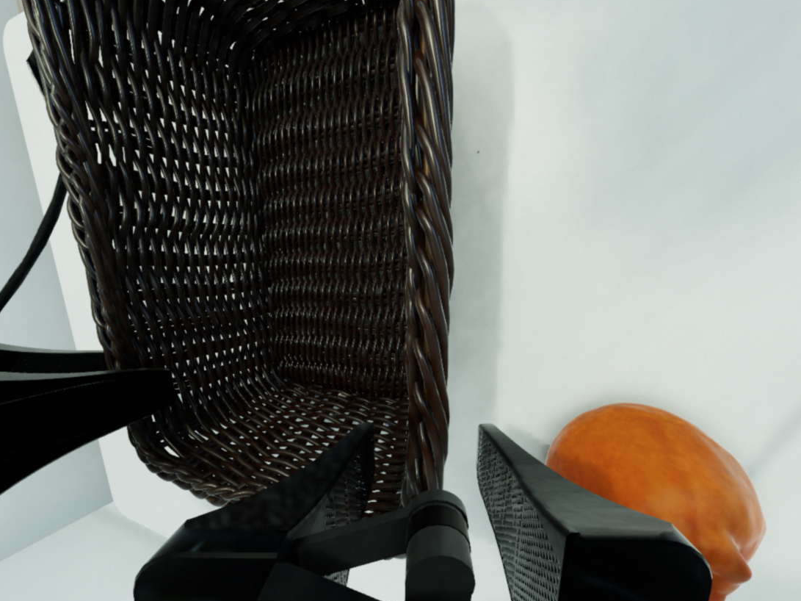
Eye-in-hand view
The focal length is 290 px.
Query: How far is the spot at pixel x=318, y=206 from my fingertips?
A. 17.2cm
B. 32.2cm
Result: A
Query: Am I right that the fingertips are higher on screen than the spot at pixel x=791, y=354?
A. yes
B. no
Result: B
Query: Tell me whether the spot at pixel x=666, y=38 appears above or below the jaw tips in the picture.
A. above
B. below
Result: A
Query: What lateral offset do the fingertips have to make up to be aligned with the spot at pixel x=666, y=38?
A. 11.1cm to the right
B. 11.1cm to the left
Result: A
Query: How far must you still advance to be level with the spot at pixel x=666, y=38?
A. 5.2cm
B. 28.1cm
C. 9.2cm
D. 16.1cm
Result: A
